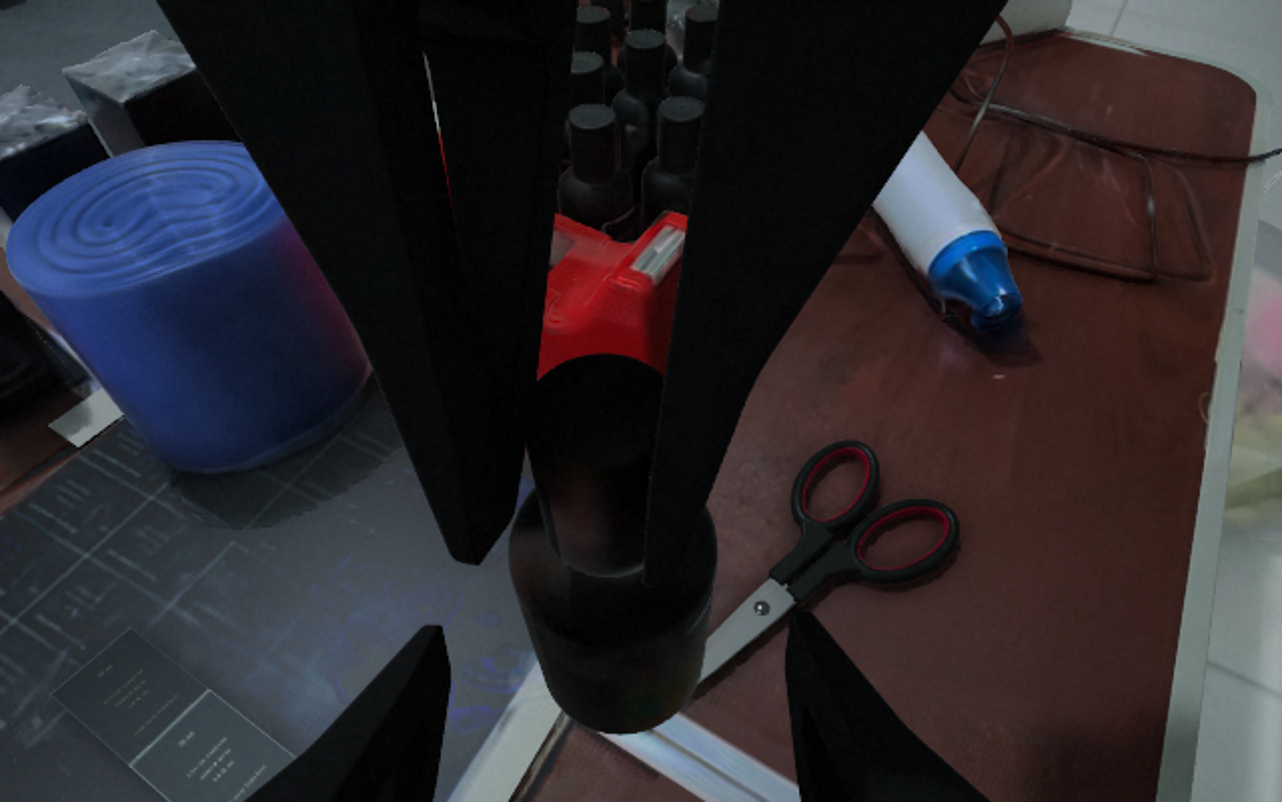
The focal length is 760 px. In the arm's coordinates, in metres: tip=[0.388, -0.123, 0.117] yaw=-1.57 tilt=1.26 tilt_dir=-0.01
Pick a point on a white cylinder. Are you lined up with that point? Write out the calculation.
White cylinder: pixel (990, 299)
Going straight down, the gripper lands at: (619, 709)
Error right in the picture ≈ 0.165 m
Error up in the picture ≈ 0.206 m
Picture right, in the arm's axes = (cos(yaw), sin(yaw)) = (cos(-1.57), sin(-1.57)) = (0.001, -1.000)
Picture up, in the arm's axes = (-sin(yaw), cos(yaw)) = (1.000, 0.001)
Move = error right × picture right + error up × picture up = 0.165 × (0.001, -1.000) + 0.206 × (1.000, 0.001) = (0.206, -0.165) m
Goal = tip + move = (0.388, -0.123) + (0.206, -0.165) = (0.594, -0.288) m
Distance to move = √(0.206² + (-0.165)²) = 0.264 m
Lined up (within 0.02 m)? 0.264 ≥ 0.02, so no
